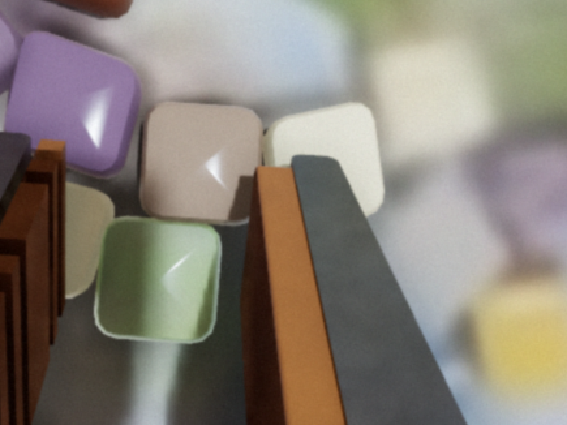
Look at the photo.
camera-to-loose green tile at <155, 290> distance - 7cm
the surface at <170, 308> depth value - 7cm
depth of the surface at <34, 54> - 7cm
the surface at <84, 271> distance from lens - 7cm
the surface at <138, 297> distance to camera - 7cm
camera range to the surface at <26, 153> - 6cm
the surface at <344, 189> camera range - 6cm
